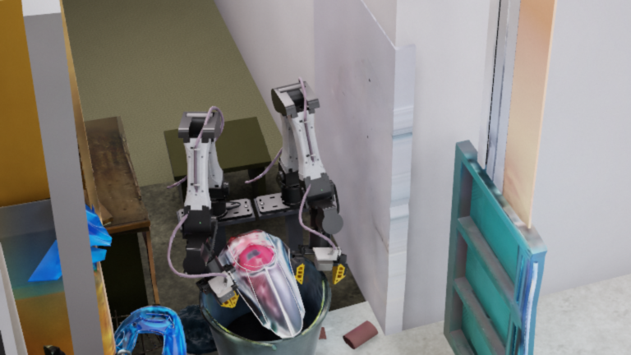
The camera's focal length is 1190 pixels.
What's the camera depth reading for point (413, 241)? 3.11 m
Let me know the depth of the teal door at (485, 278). 2.98 m
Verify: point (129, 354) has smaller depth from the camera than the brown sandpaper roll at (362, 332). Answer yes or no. yes
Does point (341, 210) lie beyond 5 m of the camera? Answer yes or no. no
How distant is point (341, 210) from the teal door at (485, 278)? 0.62 m
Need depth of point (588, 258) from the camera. 3.37 m
